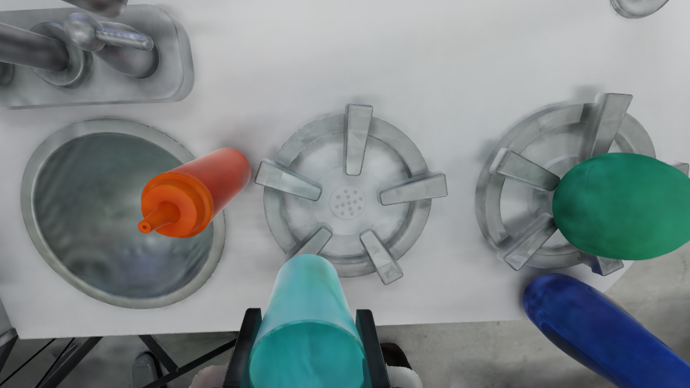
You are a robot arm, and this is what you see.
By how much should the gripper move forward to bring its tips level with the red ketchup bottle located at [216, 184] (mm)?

Roughly 42 millimeters

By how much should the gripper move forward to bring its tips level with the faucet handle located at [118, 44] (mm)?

Roughly 63 millimeters

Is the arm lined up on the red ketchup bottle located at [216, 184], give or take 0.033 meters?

No

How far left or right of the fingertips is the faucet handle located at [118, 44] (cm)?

Left: 9.7 centimeters

